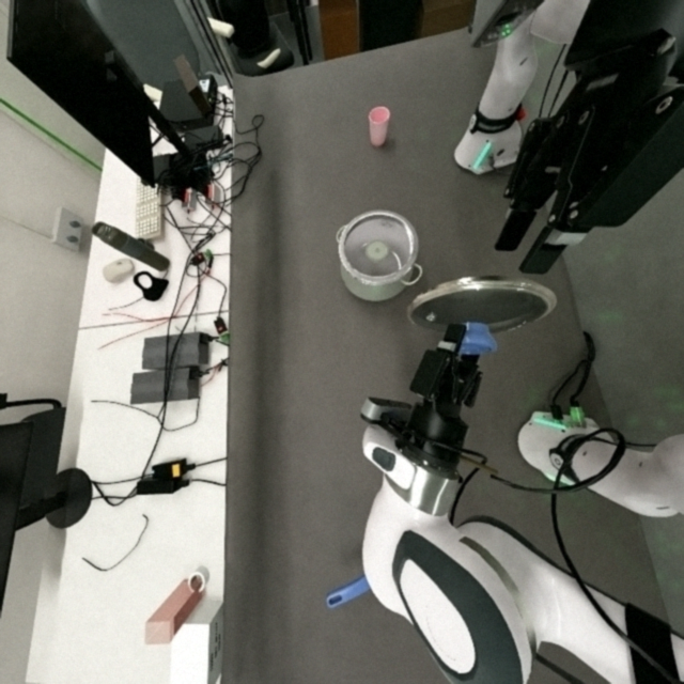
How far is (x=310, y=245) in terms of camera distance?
2.595 ft

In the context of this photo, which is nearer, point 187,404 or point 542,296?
point 542,296

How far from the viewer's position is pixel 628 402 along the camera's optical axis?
1.809 ft

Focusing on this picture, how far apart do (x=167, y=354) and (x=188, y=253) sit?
0.454 m

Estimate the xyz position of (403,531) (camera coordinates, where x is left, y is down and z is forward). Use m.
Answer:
(-0.074, 0.227, 0.237)

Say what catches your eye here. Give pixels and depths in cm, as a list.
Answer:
- red box (168, 615): 54.8 cm
- bottle (122, 246): 69.8 cm
- saucepan (359, 583): 50.5 cm
- glass lid (429, 312): 27.1 cm

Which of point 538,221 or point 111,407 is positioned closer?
point 538,221

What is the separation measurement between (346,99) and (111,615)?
85.32 inches

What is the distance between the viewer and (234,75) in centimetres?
96.3

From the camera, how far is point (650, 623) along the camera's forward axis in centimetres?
17.0

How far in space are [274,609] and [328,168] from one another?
1.581 m

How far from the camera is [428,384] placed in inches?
9.17

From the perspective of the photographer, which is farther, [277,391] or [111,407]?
[111,407]

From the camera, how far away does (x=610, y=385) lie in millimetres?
588

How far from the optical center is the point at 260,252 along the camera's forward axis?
0.811m

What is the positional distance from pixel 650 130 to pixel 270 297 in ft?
2.635

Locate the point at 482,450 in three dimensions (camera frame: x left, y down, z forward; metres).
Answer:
(-0.434, 0.335, 0.610)

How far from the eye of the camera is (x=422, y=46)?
892 millimetres
